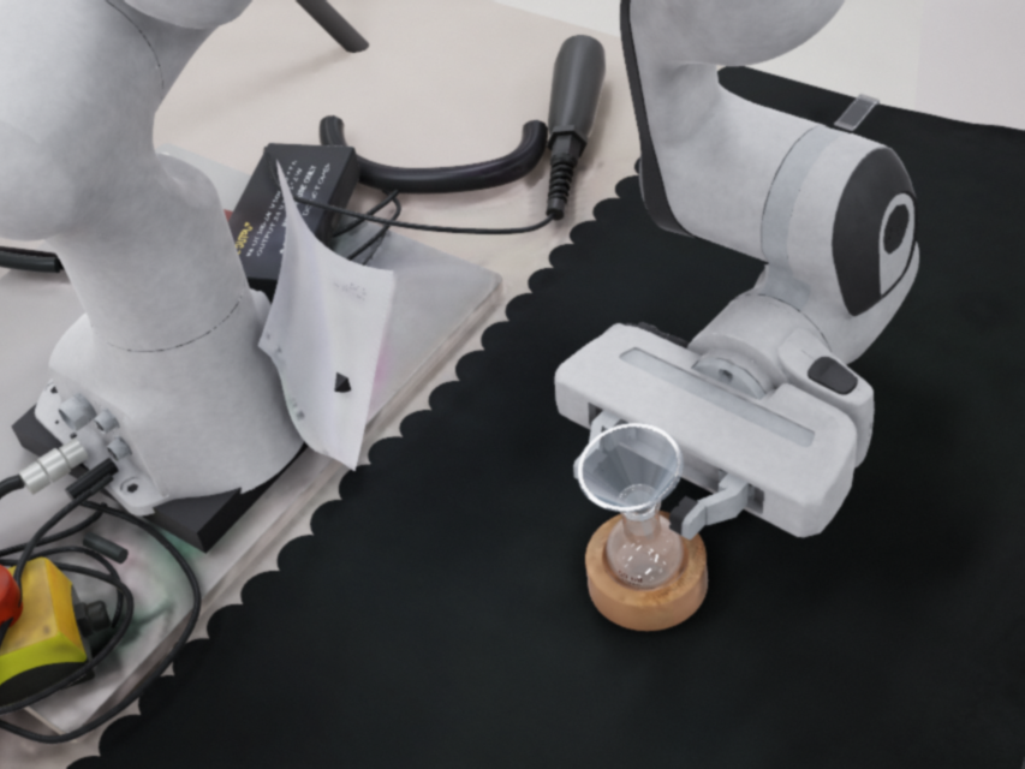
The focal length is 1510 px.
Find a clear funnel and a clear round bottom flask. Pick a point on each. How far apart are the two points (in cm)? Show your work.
Clear funnel: pixel (625, 454), depth ~ 94.7 cm
Clear round bottom flask: pixel (645, 560), depth ~ 97.1 cm
Offset across the image ~ 7.1 cm
Depth offset = 97.1 - 94.7 = 2.4 cm
Total distance = sqrt(offset across the image**2 + depth offset**2) = sqrt(7.1**2 + 2.4**2) = 7.5 cm
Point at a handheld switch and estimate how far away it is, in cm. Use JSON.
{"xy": [576, 90], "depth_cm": 133.6}
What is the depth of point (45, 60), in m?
0.816
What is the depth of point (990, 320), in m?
1.131
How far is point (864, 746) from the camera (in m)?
0.916
